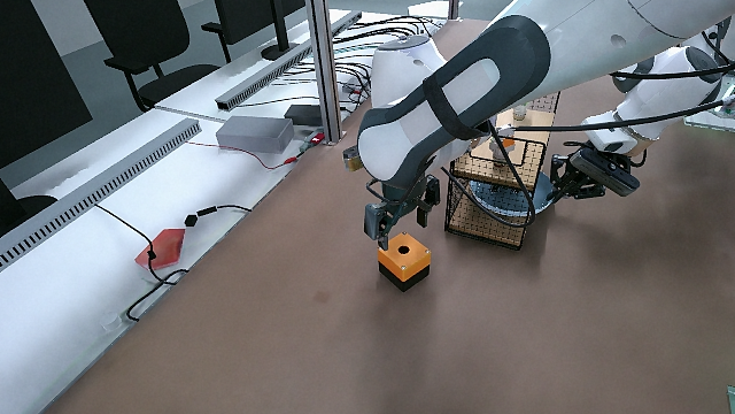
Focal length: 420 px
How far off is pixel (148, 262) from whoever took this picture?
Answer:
33.9 inches
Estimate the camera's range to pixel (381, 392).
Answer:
25.6 inches
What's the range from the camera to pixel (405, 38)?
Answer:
20.9 inches
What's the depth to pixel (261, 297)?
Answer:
31.7 inches
